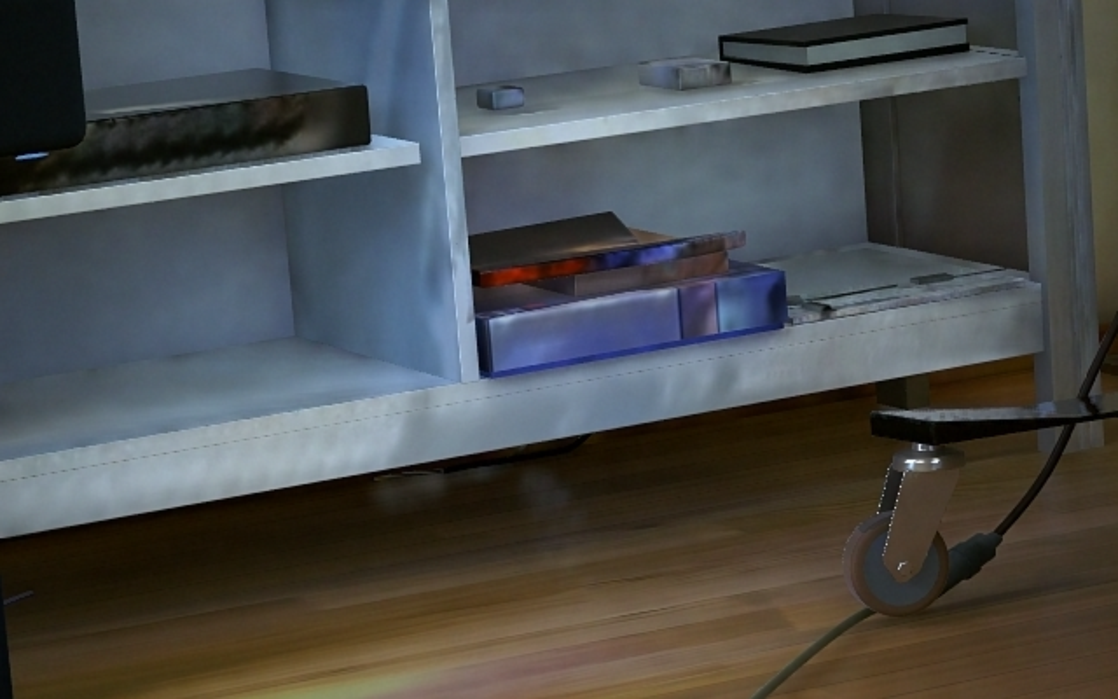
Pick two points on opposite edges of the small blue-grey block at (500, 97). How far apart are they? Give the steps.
Real span ≈ 3.8 cm
Opposite edges: (477, 97), (523, 97)
Apparent span = 523 - 477 = 46 px
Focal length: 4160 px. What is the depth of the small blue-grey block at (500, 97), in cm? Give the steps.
Depth = focal length × real span / apparent span = 4160 × 3.8 / 46 = 343.7 cm
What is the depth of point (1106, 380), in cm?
378.8
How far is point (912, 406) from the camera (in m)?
3.722
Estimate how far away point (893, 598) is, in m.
2.926
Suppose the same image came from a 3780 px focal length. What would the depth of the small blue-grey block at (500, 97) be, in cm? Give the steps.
Depth = focal length × real span / apparent span = 3780 × 3.8 / 46 = 312.3 cm
